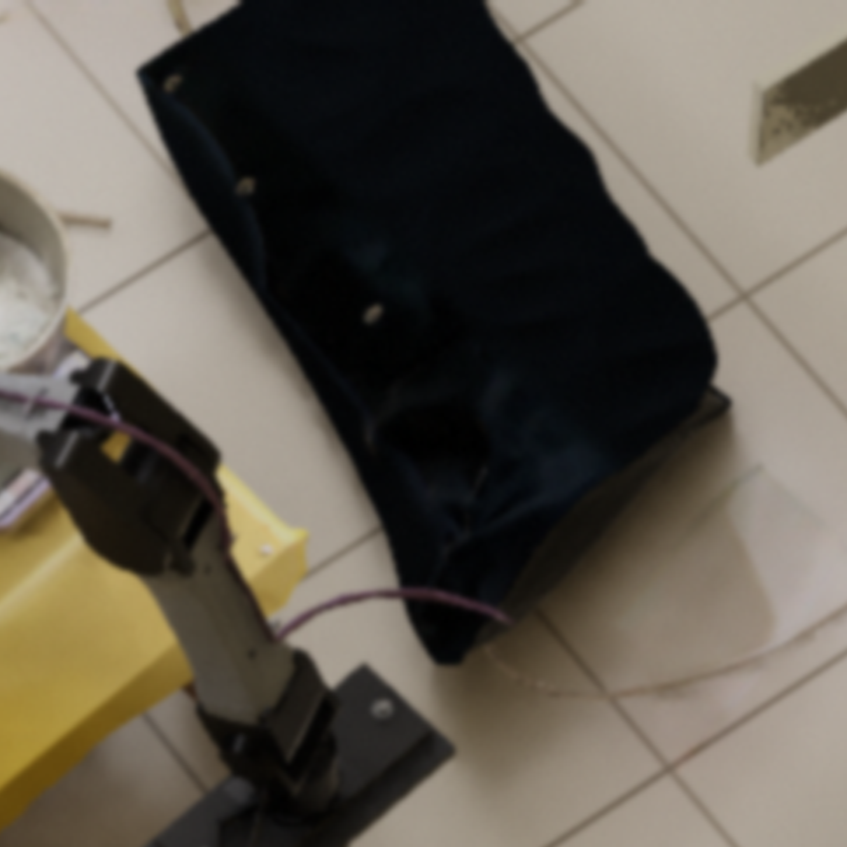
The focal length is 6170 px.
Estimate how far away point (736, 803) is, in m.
4.731
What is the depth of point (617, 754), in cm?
475.4
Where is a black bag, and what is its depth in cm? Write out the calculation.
Pixel: (505, 376)
Edge pixels: (297, 360), (612, 198)
Size in pixels = sqrt((612 - 297)^2 + (360 - 198)^2) = 354 px
True size ≈ 27.8 cm
Depth = focal length * true size / size in pixels = 6170 * 27.8 / 354 = 484.5 cm
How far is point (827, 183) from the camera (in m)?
4.967
